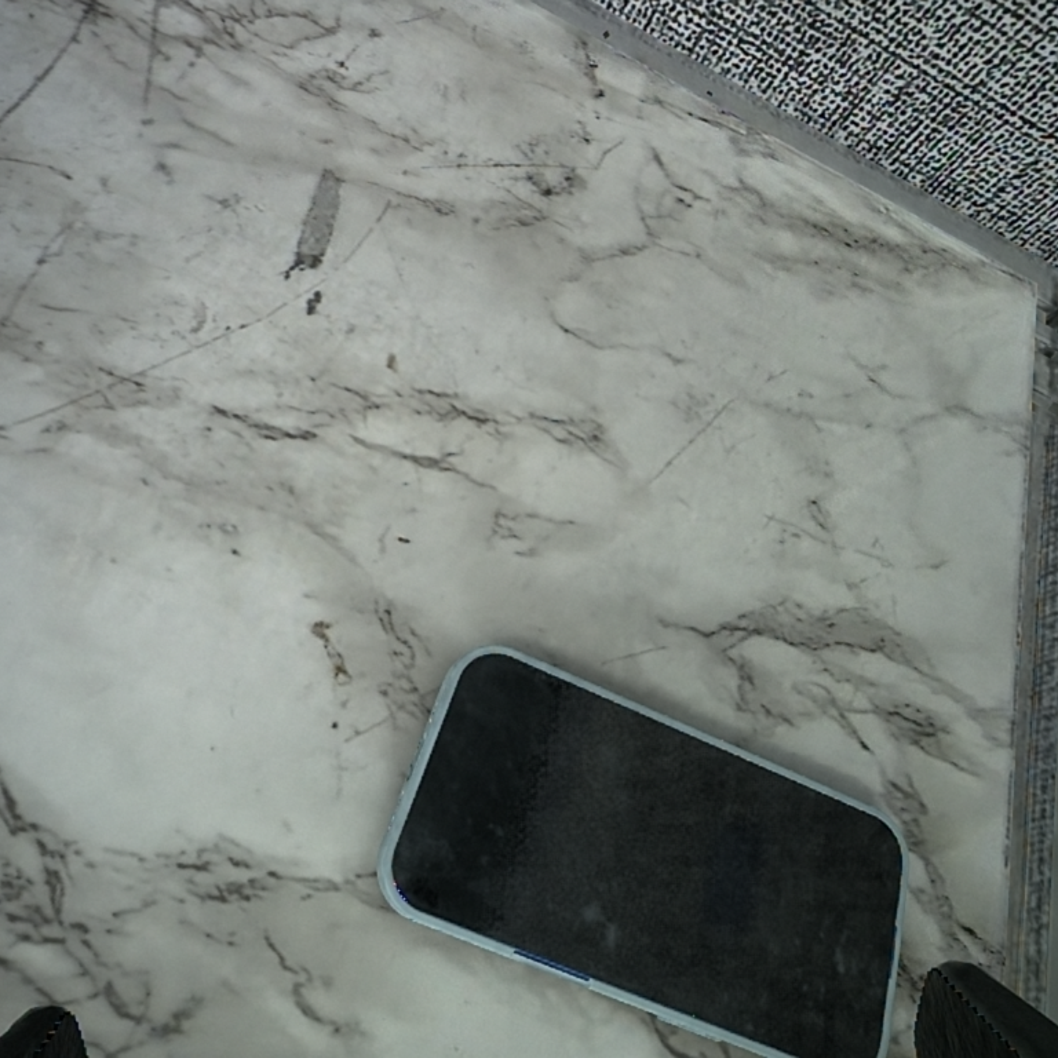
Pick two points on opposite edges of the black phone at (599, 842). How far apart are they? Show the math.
True span ≈ 14.4 cm
Edge pixels: (425, 767), (891, 969)
Span in the image = √((891 − 425)² + (969 − 767)²) = 508 px
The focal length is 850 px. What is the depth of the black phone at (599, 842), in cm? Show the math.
Depth = focal length × true span / span in the image = 850 × 14.4 / 508 = 24.1 cm
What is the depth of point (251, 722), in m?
0.221
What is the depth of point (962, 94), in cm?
37.2
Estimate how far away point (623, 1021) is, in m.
0.226
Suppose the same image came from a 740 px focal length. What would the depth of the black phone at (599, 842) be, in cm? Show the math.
Depth = focal length × true span / span in the image = 740 × 14.4 / 508 = 21.0 cm
